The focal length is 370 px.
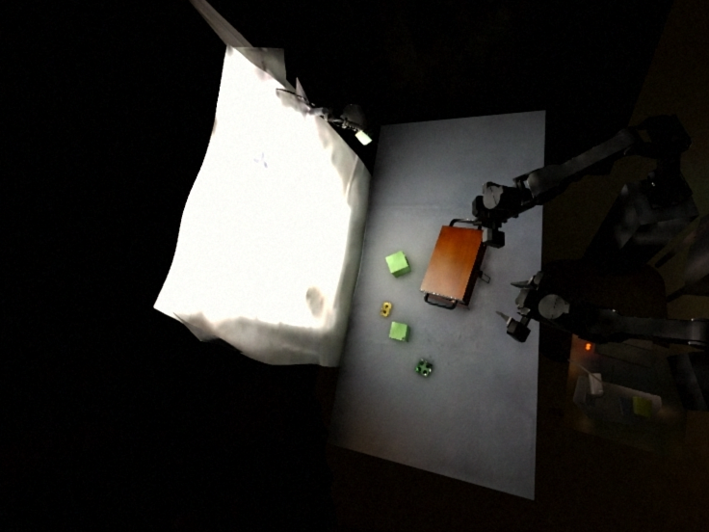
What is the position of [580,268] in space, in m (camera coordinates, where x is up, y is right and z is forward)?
(-0.010, 0.954, 1.555)

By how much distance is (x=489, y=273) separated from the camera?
3.838 feet

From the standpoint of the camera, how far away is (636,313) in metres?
1.435

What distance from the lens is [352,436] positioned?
1169 mm

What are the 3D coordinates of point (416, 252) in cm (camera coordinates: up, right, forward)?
(4.9, 21.6, 127.9)

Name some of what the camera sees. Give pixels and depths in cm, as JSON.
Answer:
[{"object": "green cube", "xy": [397, 261], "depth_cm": 122.8}, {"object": "wooden box", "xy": [451, 274], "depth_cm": 109.4}]

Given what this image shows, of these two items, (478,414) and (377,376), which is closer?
(478,414)

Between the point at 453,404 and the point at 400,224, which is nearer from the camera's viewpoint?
the point at 453,404

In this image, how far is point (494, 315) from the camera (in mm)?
1127

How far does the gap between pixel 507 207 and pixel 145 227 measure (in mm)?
1061

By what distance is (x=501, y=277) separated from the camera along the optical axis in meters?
1.154

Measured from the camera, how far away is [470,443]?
1.047 metres

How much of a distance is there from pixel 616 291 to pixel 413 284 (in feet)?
2.901

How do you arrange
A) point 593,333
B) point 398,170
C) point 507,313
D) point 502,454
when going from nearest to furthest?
1. point 593,333
2. point 502,454
3. point 507,313
4. point 398,170

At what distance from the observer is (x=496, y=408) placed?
1051 millimetres

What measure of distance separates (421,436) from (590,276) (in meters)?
1.005

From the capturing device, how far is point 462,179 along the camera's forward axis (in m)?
1.300

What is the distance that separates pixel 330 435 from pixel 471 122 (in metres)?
1.191
